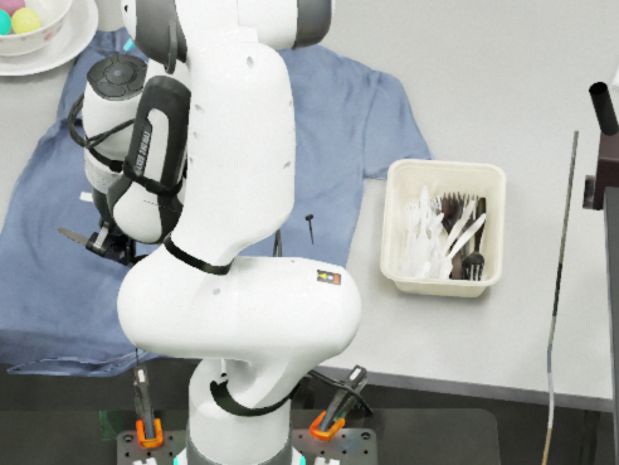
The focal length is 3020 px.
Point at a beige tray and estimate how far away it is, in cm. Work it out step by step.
Location: (486, 178)
Edge pixels: (383, 224), (504, 232)
Size in pixels = √((504 − 383)² + (232 − 224)²) = 121 px
Actual size ≈ 15.2 cm
Depth = focal length × actual size / size in pixels = 3020 × 15.2 / 121 = 379.4 cm
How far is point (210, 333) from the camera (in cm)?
315.5
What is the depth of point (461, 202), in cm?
388.5
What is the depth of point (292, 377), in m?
3.208
